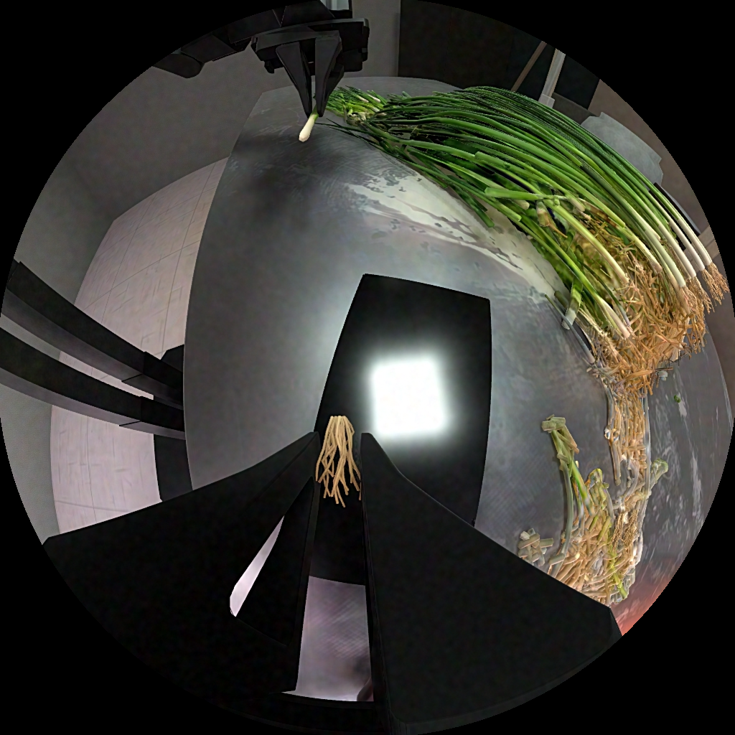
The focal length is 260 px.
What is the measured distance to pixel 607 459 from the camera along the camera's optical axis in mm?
114

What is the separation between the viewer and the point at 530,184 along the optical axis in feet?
0.44

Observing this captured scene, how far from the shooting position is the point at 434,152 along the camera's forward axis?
224 mm

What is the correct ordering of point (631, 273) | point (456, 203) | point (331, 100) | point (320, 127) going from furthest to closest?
point (331, 100)
point (320, 127)
point (456, 203)
point (631, 273)

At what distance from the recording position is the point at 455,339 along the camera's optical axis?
14.0cm

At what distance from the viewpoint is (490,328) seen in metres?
0.14

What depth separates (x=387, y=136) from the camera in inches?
8.70

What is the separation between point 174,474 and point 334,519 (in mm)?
845

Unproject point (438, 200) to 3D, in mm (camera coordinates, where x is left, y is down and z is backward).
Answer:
(-64, -152, -192)

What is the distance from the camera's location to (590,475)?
11.0 centimetres

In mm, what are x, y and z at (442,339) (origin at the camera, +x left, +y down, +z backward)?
(-43, -16, -140)

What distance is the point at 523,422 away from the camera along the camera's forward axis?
0.13 metres

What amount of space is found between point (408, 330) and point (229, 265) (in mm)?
146

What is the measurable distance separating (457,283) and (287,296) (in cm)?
11.3

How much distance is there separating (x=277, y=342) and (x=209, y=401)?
56 millimetres

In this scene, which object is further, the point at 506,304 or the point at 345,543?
the point at 506,304

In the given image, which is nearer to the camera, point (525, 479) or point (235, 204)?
point (525, 479)
